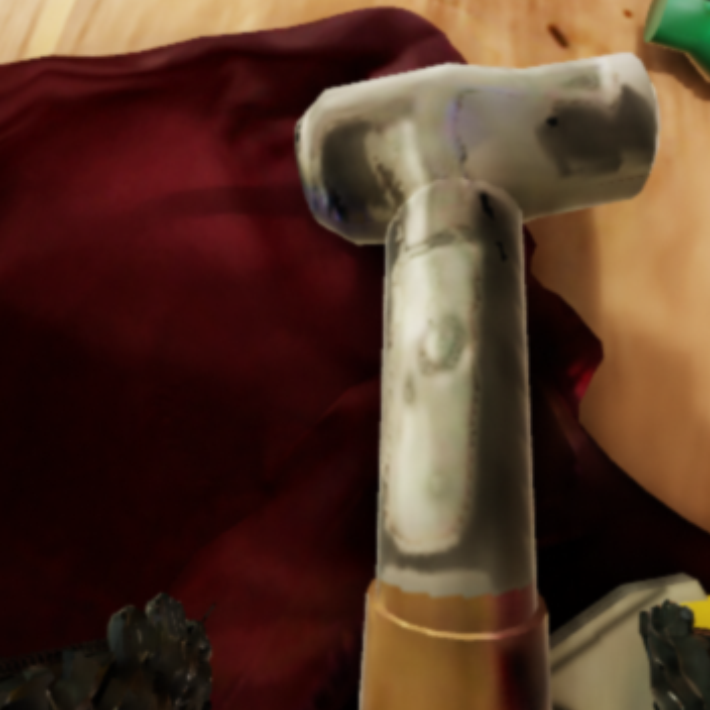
Question: The spot at [35, 587] is how far from the camera? Answer in a sentence.
Answer: It's about 8.9 cm away.

Question: Estimate how far from the lens the spot at [581, 614] is. Tell me briefly.
Answer: Roughly 8.2 cm.

Question: How much distance separates the camera from the spot at [174, 255]? Answer in a sentence.
Answer: It's 9.3 cm away.

Question: How far does the spot at [17, 519] lie from the point of view of this shot? Answer in a sentence.
Answer: I'd estimate 9.0 cm.

Question: How far does the spot at [3, 624] lie from the point of view of this shot? Answer in a sentence.
Answer: The camera is 8.7 cm from the spot at [3, 624].

